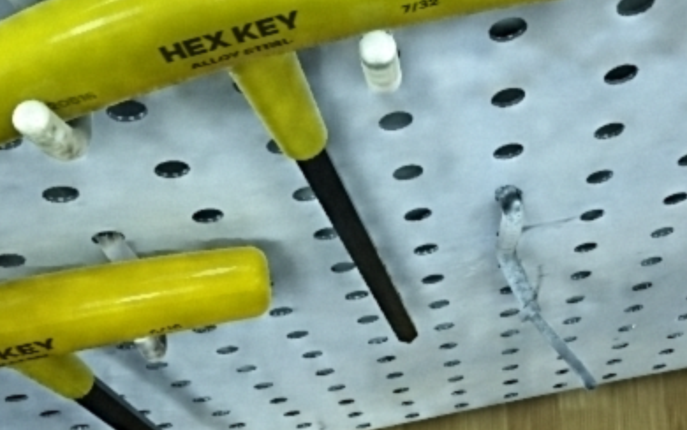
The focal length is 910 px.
Estimate the camera's range to the spot at (x=0, y=120). Use mm. Just the number.
142
Estimate the camera's range to the spot at (x=71, y=312). Use mm. Just the number.
218
Estimate the camera's range to the spot at (x=30, y=244). Use mm. Just the number.
227
Estimate the camera's range to the spot at (x=568, y=192). Use mm. Just the number.
248
Estimate the camera's range to the spot at (x=539, y=363). Use mm. Just the number.
404
Estimate the camera's range to the spot at (x=25, y=360). Use mm. Just the number.
228
For this image, determine the depth of the spot at (x=339, y=83). Use mm. Just the number.
185
How far is it from the spot at (x=30, y=244) over to the spot at (x=71, y=312) in mm? Just the number.
22
